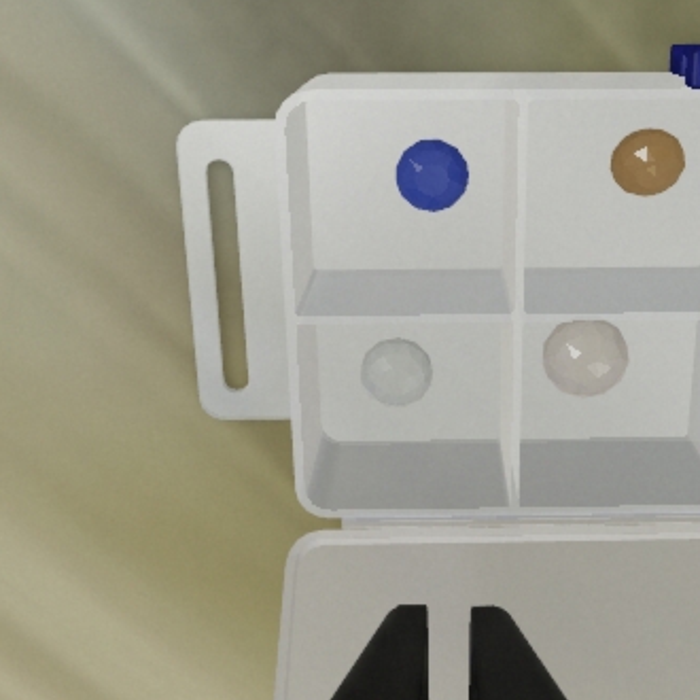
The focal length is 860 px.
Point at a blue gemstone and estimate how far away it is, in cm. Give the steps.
Position in the image: (435, 175)
Endpoints: (396, 176), (468, 176)
Size in the image = 468 − 396 = 72 px
True size ≈ 1.1 cm
Distance = focal length × true size / size in the image = 860 × 1.1 / 72 = 13.1 cm
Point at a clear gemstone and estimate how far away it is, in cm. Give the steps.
Position in the image: (385, 382)
Endpoints: (361, 372), (432, 372)
Size in the image = 432 − 361 = 71 px
True size ≈ 1.2 cm
Distance = focal length × true size / size in the image = 860 × 1.2 / 71 = 14.5 cm
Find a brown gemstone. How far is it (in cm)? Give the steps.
Position in the image: (643, 164)
Endpoints: (621, 188), (674, 135)
Size in the image = √((674 − 621)² + (188 − 135)²) = 75 px
True size ≈ 1.1 cm
Distance = focal length × true size / size in the image = 860 × 1.1 / 75 = 12.6 cm
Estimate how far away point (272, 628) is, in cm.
16.1
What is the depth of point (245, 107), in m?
0.134
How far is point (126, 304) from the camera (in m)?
0.142
